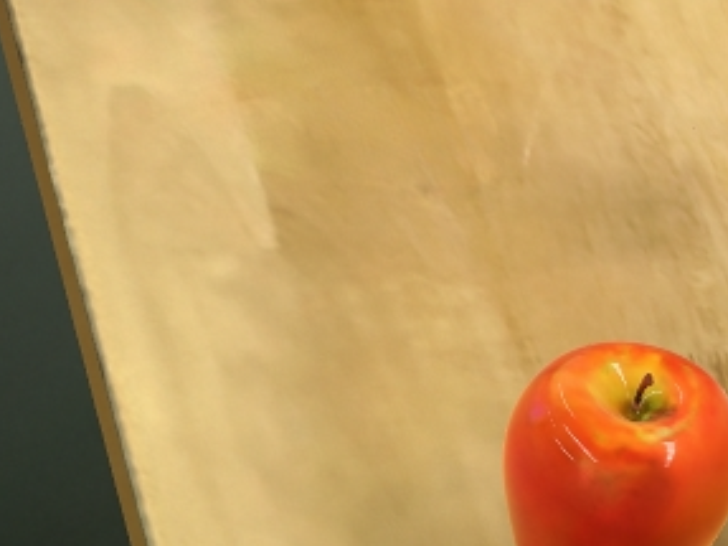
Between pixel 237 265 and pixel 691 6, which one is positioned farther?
pixel 691 6

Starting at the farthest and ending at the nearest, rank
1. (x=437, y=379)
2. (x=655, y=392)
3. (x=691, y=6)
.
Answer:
(x=691, y=6), (x=437, y=379), (x=655, y=392)

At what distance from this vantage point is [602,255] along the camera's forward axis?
155.2 centimetres

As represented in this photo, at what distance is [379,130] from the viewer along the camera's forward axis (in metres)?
1.578

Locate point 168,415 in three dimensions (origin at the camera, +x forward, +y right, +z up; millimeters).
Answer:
(1467, -63, -46)

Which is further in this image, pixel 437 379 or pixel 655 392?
pixel 437 379

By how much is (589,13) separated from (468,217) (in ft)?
0.399

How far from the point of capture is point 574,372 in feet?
4.578

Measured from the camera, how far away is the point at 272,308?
150.8 centimetres

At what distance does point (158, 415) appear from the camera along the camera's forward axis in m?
1.466

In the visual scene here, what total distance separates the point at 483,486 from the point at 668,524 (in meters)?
0.104

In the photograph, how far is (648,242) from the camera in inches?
61.41

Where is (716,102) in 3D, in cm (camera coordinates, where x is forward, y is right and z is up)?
(161.7, 12.5, 6.0)

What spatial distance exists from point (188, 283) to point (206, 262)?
12 millimetres

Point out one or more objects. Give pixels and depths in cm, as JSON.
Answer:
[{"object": "red apple", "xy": [660, 432], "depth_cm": 137.9}]

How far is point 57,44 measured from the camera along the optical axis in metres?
1.582

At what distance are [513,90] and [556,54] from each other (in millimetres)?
27

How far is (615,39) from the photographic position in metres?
1.632
